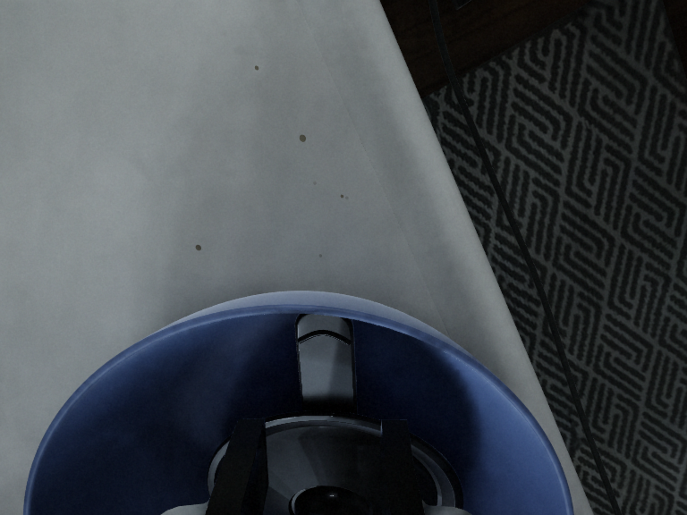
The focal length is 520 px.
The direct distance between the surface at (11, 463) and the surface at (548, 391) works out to 1202 millimeters.
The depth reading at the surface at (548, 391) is 1225 millimeters.
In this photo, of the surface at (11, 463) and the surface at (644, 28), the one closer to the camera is the surface at (11, 463).
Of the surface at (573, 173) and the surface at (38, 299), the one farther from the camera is the surface at (573, 173).
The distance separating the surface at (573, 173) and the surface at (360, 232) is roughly 1018 millimeters.
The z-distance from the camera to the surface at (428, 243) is 198 millimeters.
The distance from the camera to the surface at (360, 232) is 197 millimeters.
